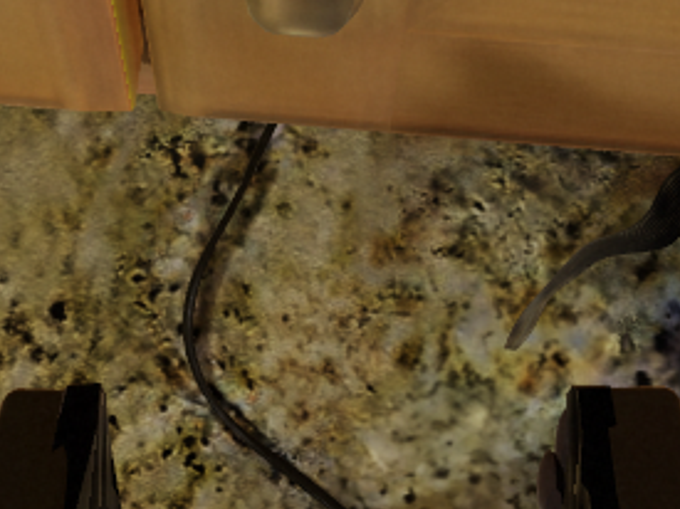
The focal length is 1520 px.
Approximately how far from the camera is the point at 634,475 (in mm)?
104

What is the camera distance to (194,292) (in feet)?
2.400

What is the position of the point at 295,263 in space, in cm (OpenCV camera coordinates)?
(-2.3, 0.5, 77.6)

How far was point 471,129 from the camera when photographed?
0.235m

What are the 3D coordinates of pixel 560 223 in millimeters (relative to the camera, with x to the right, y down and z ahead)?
(114, -16, 791)

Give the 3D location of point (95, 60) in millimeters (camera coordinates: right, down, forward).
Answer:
(-36, -28, 223)

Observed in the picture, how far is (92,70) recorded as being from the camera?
0.737 feet

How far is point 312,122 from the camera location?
236 mm

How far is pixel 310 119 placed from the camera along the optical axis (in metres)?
0.235

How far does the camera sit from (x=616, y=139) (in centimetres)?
23.4

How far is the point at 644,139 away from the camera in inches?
9.19

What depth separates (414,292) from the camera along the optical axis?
77.2cm
